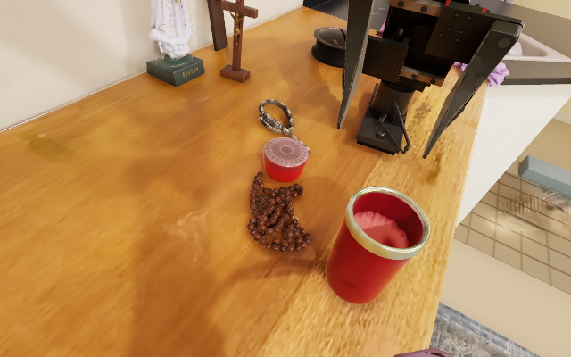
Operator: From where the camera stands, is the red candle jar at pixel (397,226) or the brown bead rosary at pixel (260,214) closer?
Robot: the red candle jar
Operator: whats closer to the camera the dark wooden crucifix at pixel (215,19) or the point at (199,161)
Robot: the point at (199,161)
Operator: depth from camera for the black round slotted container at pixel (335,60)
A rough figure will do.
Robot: about 0.74 m
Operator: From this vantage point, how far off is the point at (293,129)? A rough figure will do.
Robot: about 0.54 m
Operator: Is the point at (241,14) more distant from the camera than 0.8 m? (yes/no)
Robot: no
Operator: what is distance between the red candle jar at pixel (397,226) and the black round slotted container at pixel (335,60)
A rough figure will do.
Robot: about 0.53 m
